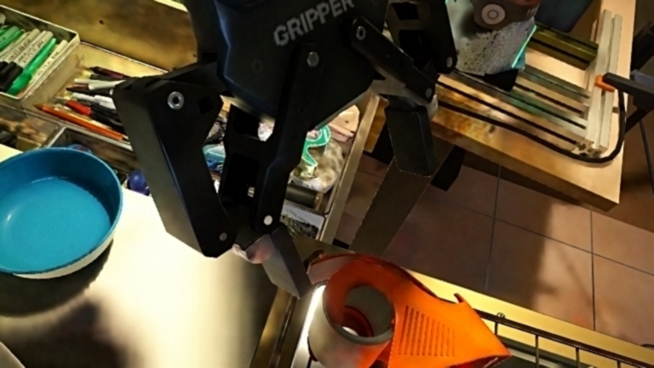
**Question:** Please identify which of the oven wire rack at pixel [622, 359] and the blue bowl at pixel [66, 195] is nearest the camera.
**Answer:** the oven wire rack

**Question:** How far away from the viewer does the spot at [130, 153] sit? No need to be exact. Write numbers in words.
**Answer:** sixty-eight centimetres

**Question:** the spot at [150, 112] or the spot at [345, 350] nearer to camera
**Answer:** the spot at [150, 112]

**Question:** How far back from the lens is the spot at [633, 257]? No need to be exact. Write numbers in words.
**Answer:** one hundred seventy-one centimetres

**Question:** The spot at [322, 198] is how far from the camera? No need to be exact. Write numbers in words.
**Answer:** seventy-one centimetres

